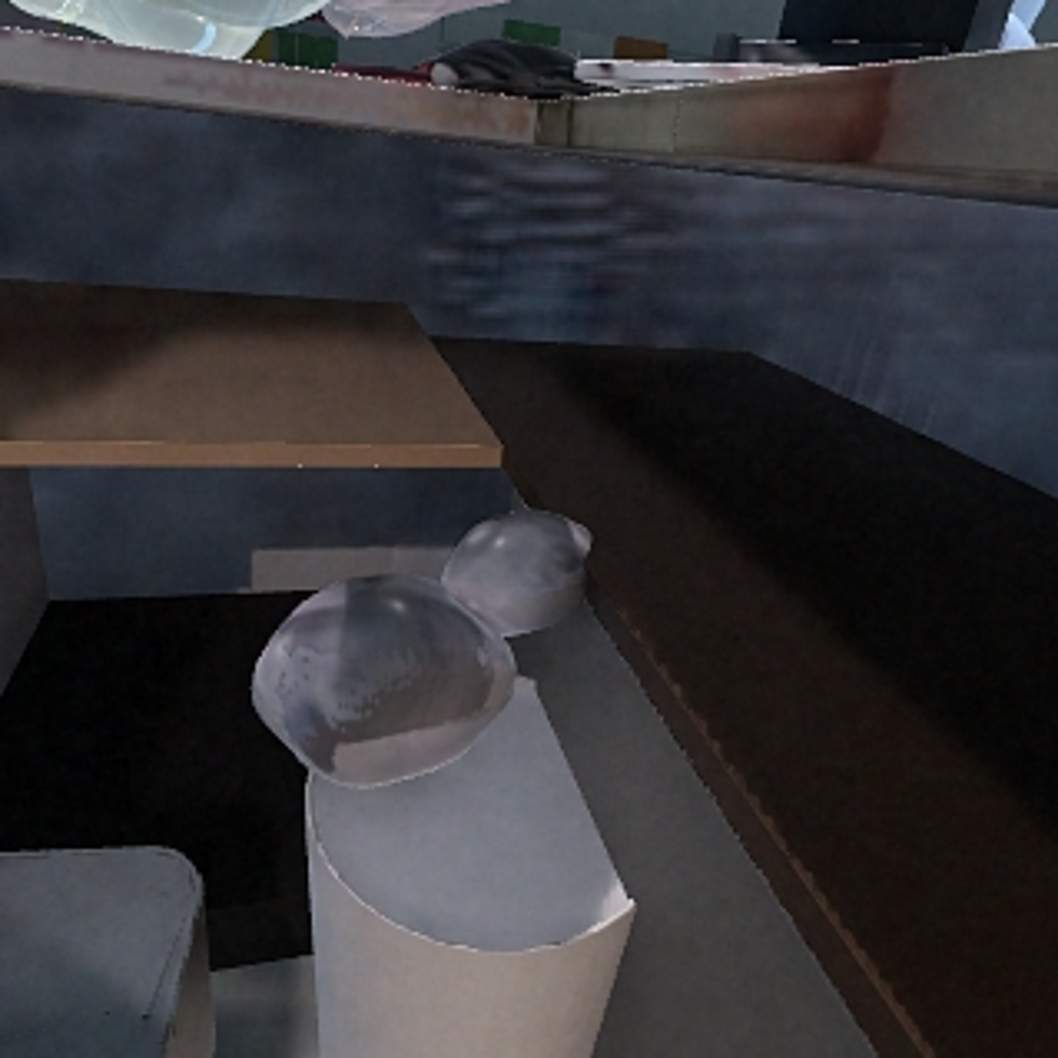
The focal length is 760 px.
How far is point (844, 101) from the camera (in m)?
0.219
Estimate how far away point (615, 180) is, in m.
1.069
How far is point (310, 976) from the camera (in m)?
0.764
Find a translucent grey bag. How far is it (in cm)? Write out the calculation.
Location: (426, 655)
Edge pixels: (265, 726), (583, 593)
Size in pixels = √((583 - 265)² + (726 - 593)²) = 345 px
True size ≈ 18.4 cm
Distance from the camera = focal length × true size / size in pixels = 760 × 18.4 / 345 = 40.5 cm
